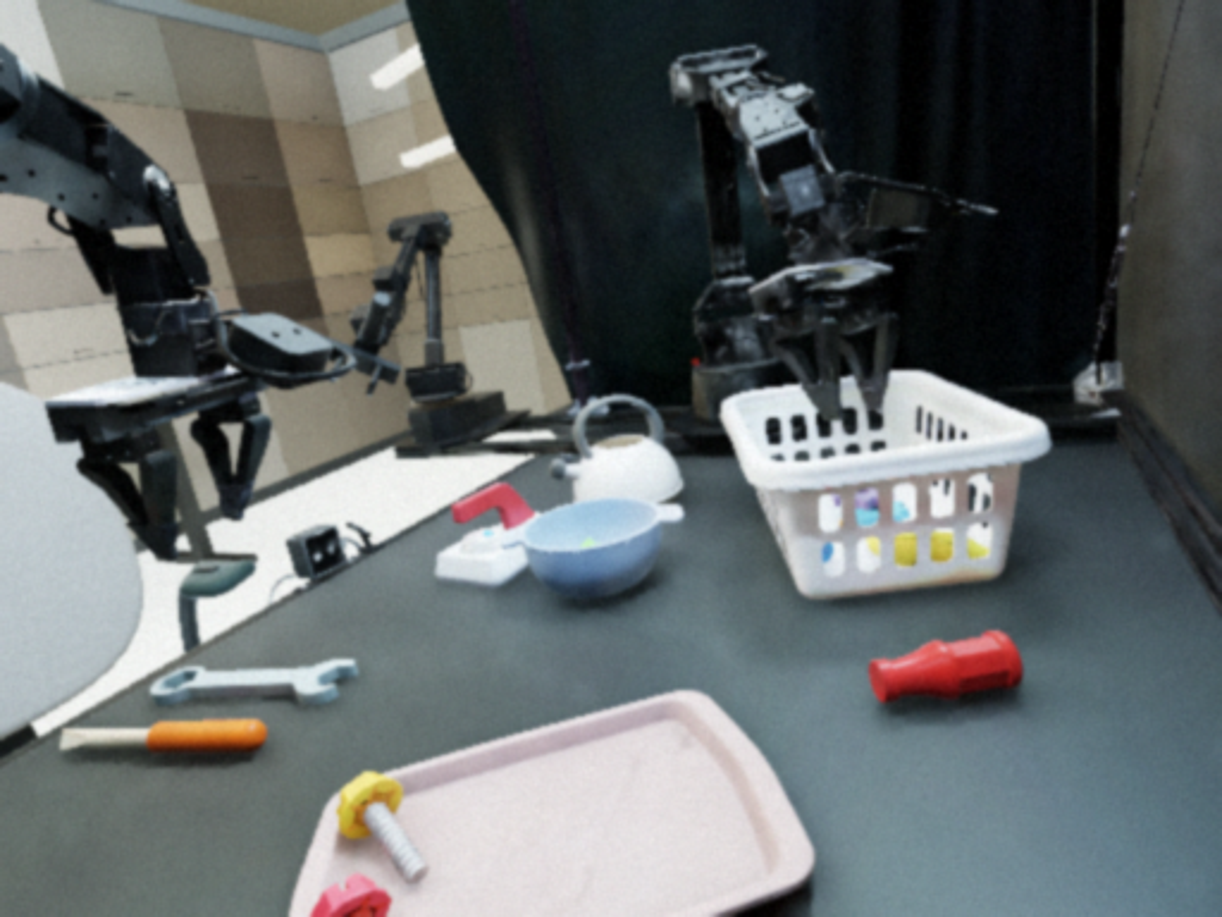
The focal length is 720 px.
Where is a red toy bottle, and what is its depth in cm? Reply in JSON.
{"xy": [951, 665], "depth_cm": 39.0}
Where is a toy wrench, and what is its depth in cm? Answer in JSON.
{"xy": [223, 684], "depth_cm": 53.3}
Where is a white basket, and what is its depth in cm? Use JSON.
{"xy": [1003, 450], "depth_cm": 46.1}
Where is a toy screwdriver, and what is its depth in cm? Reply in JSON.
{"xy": [247, 739], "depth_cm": 45.3}
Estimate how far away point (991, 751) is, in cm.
36.1
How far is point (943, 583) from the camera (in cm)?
52.0
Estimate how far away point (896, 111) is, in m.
0.934
